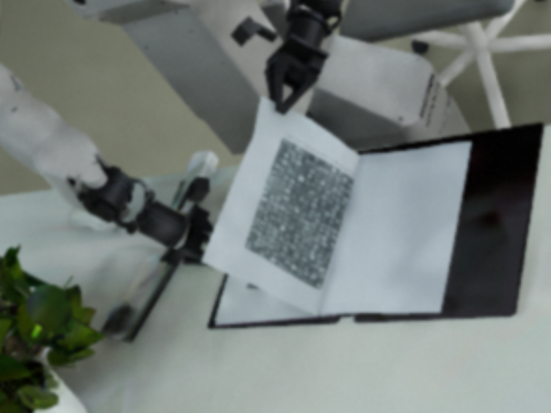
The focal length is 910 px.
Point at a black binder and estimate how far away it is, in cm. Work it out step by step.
Pixel: (374, 221)
Edge pixels: (221, 211), (526, 240)
Size in the image = √((526 - 221)² + (240 - 211)²) = 306 px
Actual size ≈ 42.0 cm
Distance = focal length × actual size / size in the image = 910 × 42.0 / 306 = 124.9 cm
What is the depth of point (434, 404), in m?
1.124
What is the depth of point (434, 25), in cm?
207.3
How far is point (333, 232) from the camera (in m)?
1.354
